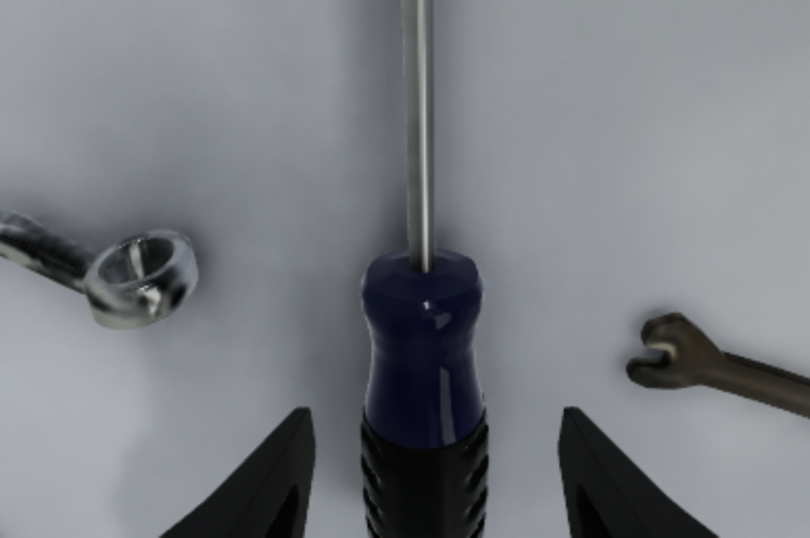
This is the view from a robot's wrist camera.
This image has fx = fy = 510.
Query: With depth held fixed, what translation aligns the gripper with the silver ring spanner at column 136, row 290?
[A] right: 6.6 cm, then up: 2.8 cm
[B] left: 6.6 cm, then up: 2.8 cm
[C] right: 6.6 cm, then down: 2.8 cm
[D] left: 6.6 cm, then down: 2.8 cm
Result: B
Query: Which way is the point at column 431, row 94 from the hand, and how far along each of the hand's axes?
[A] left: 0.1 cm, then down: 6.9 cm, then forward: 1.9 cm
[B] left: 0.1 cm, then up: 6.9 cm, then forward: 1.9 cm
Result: B
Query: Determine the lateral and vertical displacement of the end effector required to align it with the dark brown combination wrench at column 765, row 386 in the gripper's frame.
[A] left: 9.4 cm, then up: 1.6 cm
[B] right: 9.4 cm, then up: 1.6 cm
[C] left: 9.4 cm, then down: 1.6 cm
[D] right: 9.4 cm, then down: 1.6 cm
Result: D
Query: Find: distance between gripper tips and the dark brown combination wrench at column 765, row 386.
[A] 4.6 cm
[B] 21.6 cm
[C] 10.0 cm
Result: C
